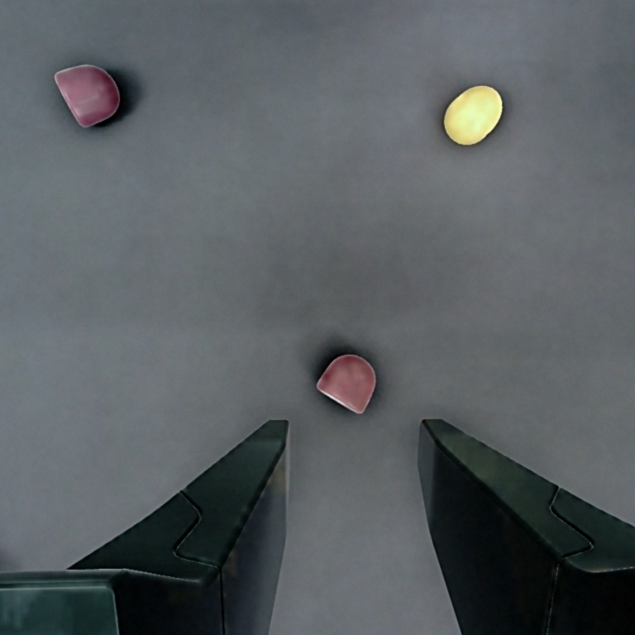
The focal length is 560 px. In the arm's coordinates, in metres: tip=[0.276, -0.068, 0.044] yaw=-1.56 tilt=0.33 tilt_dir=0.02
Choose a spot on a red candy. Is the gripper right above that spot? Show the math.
Red candy: at (356, 384)
Spot straight below the gripper: (345, 420)
Offset right in the picture ≈ 0.002 m
Offset up in the picture ≈ 0.010 m
Picture right, in the arm's axes = (cos(yaw), sin(yaw)) = (cos(-1.56), sin(-1.56)) = (0.011, -1.000)
Picture up, in the arm's axes = (-sin(yaw), cos(yaw)) = (1.000, 0.011)
Move = offset right × picture right + offset up × picture up = 0.002 × (0.011, -1.000) + 0.010 × (1.000, 0.011) = (0.010, -0.002) m
New position = tip + move = (0.276, -0.068) + (0.010, -0.002) = (0.286, -0.070) m
Distance to move = √(0.010² + (-0.002)²) = 0.010 m
Lined up (within 0.02 m)? 0.010 < 0.02, so yes
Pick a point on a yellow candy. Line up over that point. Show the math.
Yellow candy: at (468, 107)
Spot straight below the gripper: (345, 420)
Offset right in the picture ≈ 0.029 m
Offset up in the picture ≈ 0.077 m
Picture right, in the arm's axes = (cos(yaw), sin(yaw)) = (cos(-1.56), sin(-1.56)) = (0.011, -1.000)
Picture up, in the arm's axes = (-sin(yaw), cos(yaw)) = (1.000, 0.011)
Move = offset right × picture right + offset up × picture up = 0.029 × (0.011, -1.000) + 0.077 × (1.000, 0.011) = (0.077, -0.028) m
New position = tip + move = (0.276, -0.068) + (0.077, -0.028) = (0.353, -0.096) m
Distance to move = √(0.077² + (-0.028)²) = 0.082 m
Lined up before moving (within 0.02 m)? 0.082 ≥ 0.02, so no
